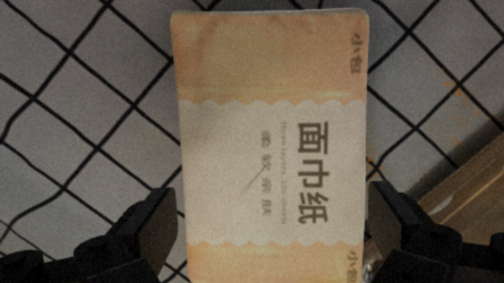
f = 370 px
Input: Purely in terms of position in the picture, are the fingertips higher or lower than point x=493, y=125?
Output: Lower.
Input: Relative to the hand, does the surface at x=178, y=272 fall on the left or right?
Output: Left.
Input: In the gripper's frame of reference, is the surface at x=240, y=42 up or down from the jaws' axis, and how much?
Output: Up: 6.4 centimeters.
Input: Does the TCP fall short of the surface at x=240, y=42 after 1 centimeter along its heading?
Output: Yep.
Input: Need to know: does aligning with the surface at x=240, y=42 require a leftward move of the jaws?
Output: Yep.
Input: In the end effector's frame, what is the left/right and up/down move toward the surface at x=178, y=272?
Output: Left: 6.8 centimeters / down: 9.8 centimeters.
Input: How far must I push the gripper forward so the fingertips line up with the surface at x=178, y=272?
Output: 9.8 centimeters.
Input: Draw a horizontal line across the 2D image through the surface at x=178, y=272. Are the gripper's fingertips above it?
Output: Yep.
